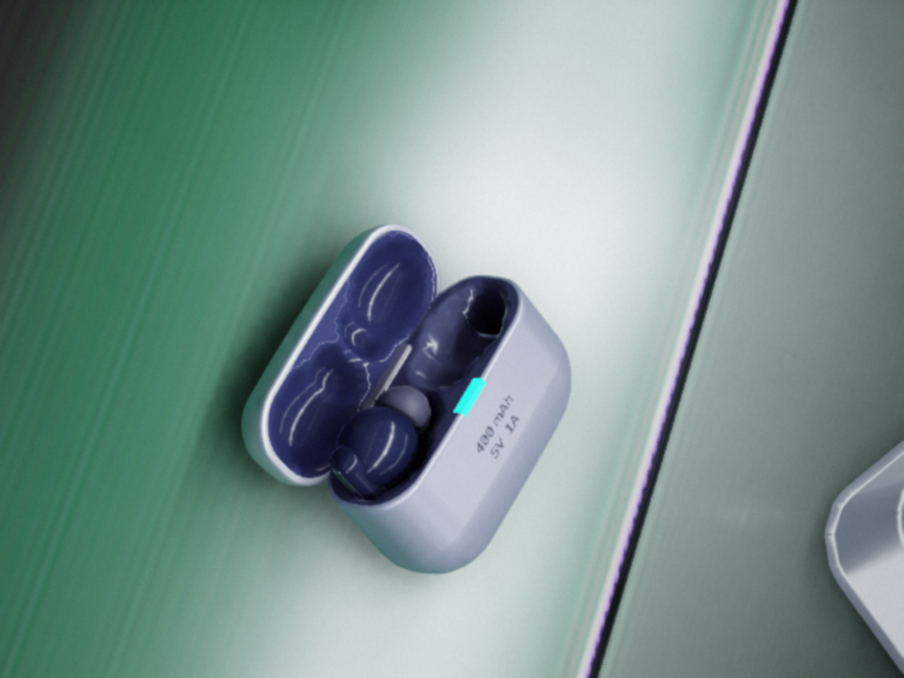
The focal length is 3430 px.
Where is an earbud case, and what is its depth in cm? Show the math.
Location: (479, 429)
Edges: (294, 323), (531, 471)
Size in pixels = √((531 − 294)² + (471 − 323)²) = 279 px
Physical size ≈ 5.6 cm
Distance from the camera = focal length × physical size / size in pixels = 3430 × 5.6 / 279 = 68.8 cm
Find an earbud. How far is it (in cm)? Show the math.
Location: (386, 449)
Edges: (343, 482), (427, 398)
Size in pixels = √((427 − 343)² + (482 − 398)²) = 119 px
Physical size ≈ 2.4 cm
Distance from the camera = focal length × physical size / size in pixels = 3430 × 2.4 / 119 = 69.2 cm
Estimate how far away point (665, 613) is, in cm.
70.3
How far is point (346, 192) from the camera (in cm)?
70.4
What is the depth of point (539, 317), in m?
0.684
